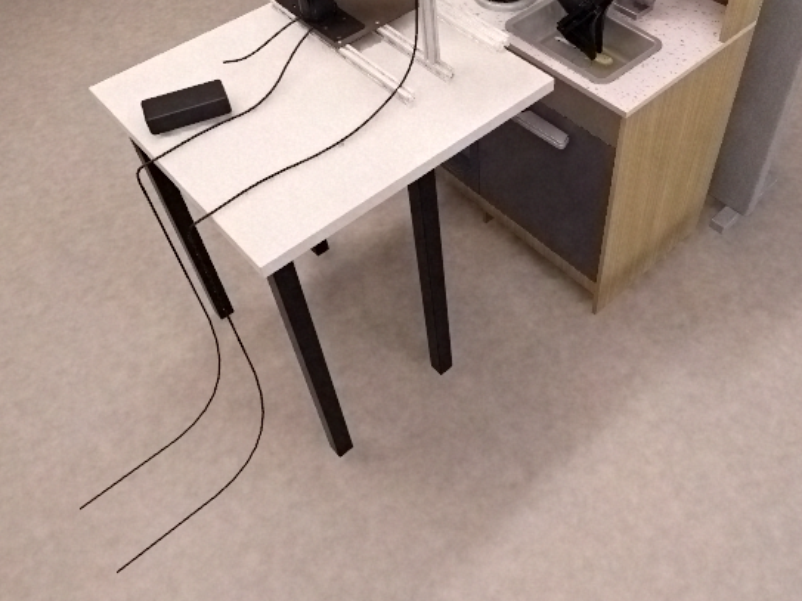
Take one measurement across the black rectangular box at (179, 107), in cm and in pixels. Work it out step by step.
True size ≈ 12.9 cm
Endpoints: (145, 118), (227, 94)
Size in the image = sqrt((227 - 145)^2 + (118 - 94)^2) = 85 px
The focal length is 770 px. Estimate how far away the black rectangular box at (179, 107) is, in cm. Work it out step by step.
Depth = focal length * true size / size in the image = 770 * 12.9 / 85 = 116.9 cm
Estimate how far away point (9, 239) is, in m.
1.95
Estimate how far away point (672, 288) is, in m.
1.79
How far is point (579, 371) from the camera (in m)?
1.65
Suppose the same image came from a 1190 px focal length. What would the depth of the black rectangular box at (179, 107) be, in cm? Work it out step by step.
Depth = focal length * true size / size in the image = 1190 * 12.9 / 85 = 180.6 cm
